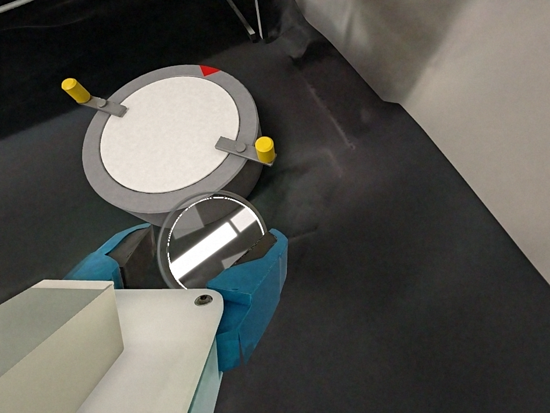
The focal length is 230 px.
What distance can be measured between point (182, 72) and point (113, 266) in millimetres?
284

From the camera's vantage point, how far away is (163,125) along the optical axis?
27.8 cm

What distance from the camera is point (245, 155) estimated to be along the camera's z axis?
248 millimetres

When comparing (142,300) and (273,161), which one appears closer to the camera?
(142,300)

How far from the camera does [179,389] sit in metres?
0.062

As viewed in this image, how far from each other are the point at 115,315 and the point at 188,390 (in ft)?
0.098

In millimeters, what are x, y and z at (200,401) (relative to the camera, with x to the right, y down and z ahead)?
(-22, 56, 66)

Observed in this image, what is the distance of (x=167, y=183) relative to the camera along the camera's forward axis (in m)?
0.248

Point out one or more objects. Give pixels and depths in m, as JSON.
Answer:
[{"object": "disc", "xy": [168, 142], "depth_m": 0.268}]

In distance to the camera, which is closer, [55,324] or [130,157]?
[55,324]

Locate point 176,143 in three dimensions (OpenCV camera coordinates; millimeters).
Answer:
(-114, -73, 266)

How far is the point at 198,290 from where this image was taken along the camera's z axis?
0.344 ft

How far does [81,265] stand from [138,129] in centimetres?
20.8

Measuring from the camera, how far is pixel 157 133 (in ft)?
0.899

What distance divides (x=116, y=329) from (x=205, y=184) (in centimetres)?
18.9

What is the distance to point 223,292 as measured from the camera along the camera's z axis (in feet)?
0.341

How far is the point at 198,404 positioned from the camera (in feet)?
0.213

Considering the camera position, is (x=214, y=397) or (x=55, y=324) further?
(x=214, y=397)
